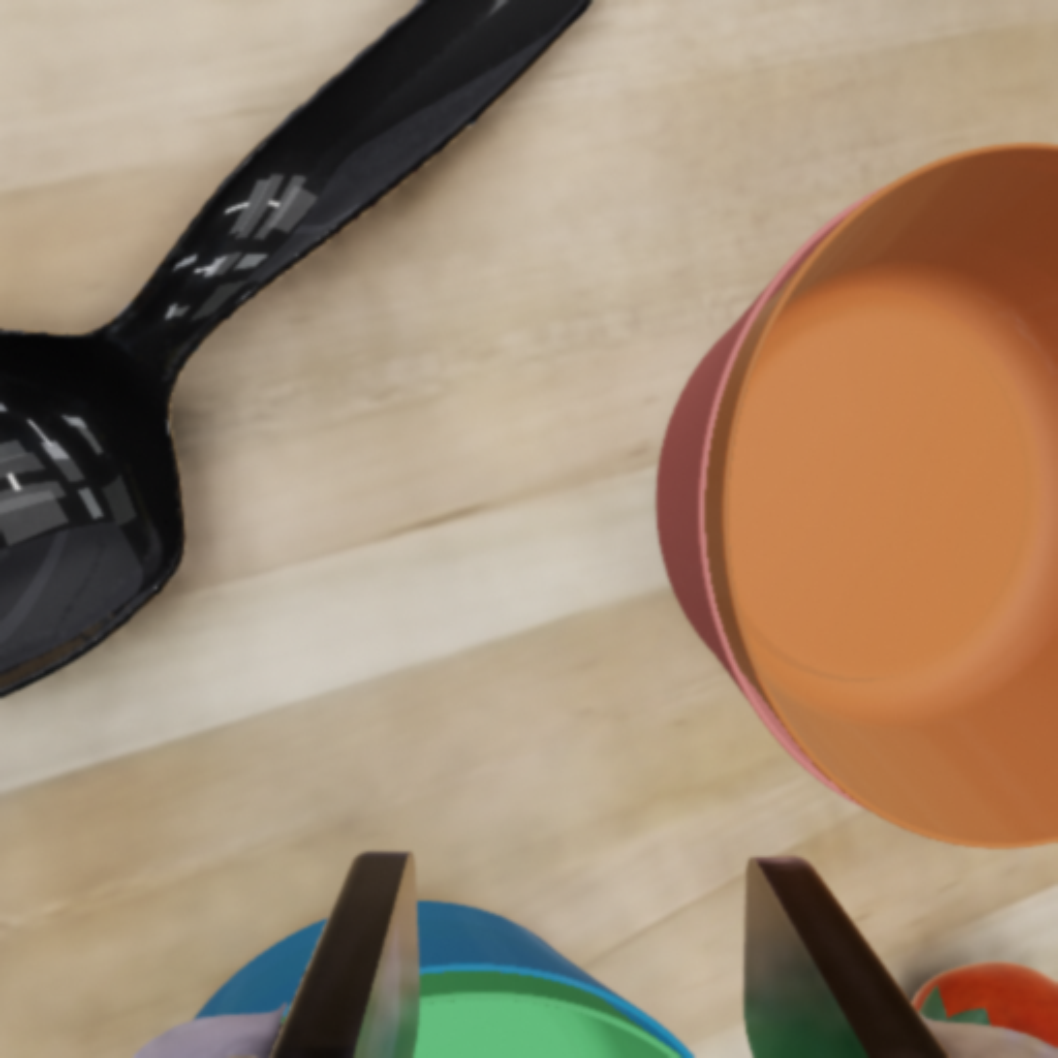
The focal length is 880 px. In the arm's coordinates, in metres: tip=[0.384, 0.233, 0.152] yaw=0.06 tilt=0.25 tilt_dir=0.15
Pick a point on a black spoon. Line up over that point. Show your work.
Black spoon: pixel (96, 521)
Going straight down, the gripper lands at: (456, 726)
Offset right in the picture ~ -0.067 m
Offset up in the picture ~ 0.044 m
Picture right, in the arm's axes = (cos(yaw), sin(yaw)) = (cos(0.06), sin(0.06)) = (0.998, 0.060)
Picture up, in the arm's axes = (-sin(yaw), cos(yaw)) = (-0.060, 0.998)
Move = offset right * picture right + offset up * picture up = -0.067 * (0.998, 0.060) + 0.044 * (-0.060, 0.998) = (-0.070, 0.040) m
Target = tip + move = (0.384, 0.233) + (-0.070, 0.040) = (0.314, 0.273) m
Distance to move = sqrt((-0.070)**2 + 0.040**2) = 0.081 m
Lined up already (within 0.02 m)? 0.081 >= 0.02, so no
